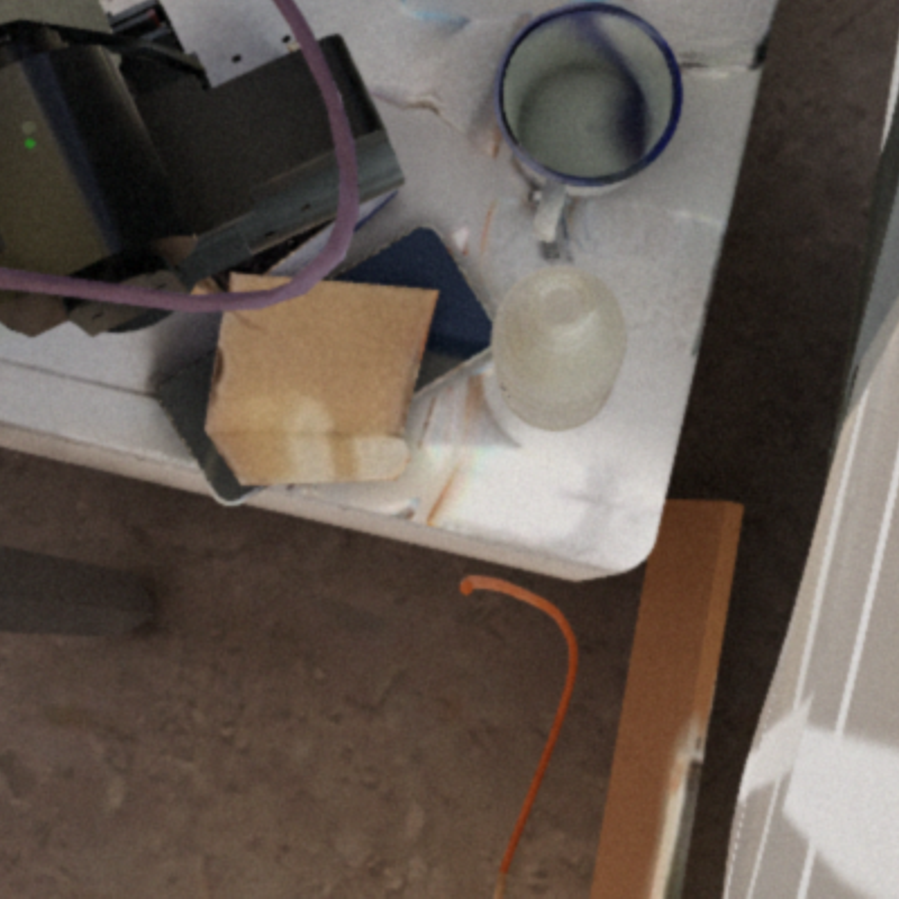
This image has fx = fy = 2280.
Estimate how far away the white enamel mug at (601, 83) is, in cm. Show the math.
True size ≈ 9.1 cm
Opposite edges: (514, 152), (662, 36)
Size in pixels = √((662 − 514)² + (152 − 36)²) = 188 px
Distance from the camera = focal length × true size / size in pixels = 2280 × 9.1 / 188 = 110.4 cm
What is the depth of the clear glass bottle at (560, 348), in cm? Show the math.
True size ≈ 5.8 cm
Opposite edges: (492, 348), (627, 348)
Size in pixels = 627 − 492 = 135 px
Distance from the camera = focal length × true size / size in pixels = 2280 × 5.8 / 135 = 98.0 cm
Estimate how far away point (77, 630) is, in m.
1.81
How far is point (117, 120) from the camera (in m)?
0.69
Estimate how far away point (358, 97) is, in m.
0.74
